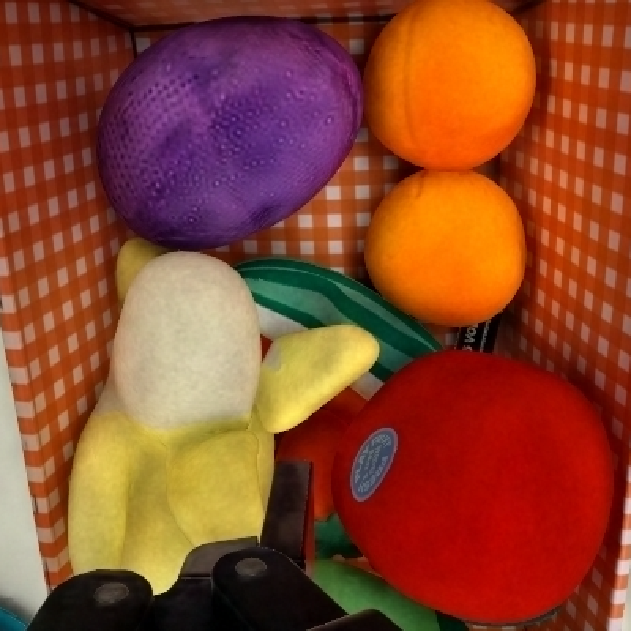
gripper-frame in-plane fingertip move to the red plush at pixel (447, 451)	3 mm left, 13 mm down.
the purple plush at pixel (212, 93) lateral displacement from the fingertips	68 mm left.
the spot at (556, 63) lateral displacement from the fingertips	33 mm right.
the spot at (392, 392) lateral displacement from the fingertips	16 mm left.
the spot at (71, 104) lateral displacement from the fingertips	113 mm left.
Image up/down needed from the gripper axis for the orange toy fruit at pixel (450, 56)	Up.
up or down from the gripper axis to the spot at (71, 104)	Up.
